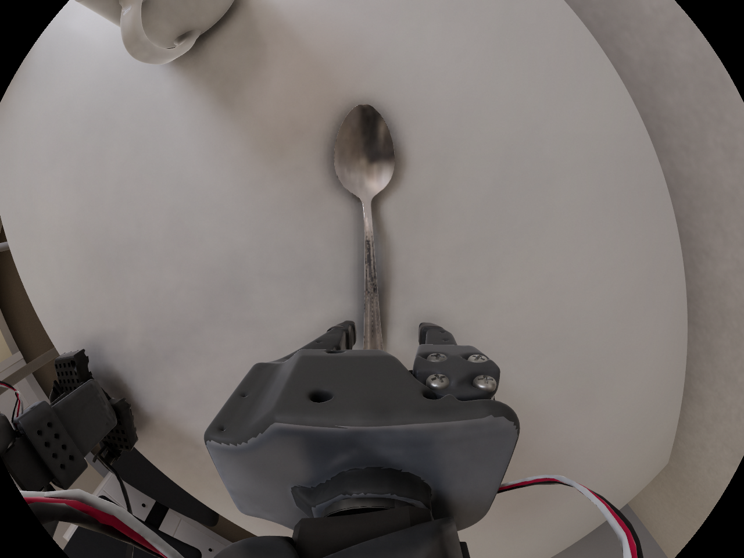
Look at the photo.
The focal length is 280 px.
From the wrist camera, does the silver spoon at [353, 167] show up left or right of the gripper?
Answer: Left
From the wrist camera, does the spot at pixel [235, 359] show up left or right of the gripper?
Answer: Left
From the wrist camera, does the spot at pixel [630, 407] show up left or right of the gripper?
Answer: Right
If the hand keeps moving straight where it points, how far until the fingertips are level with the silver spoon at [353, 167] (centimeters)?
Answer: Approximately 1.9 cm
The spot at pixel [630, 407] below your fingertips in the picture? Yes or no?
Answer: Yes
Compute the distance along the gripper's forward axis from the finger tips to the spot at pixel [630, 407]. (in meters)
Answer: Approximately 0.041 m
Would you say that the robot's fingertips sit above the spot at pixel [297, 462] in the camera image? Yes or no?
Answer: Yes
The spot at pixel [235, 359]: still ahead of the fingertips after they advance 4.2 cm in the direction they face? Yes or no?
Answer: No
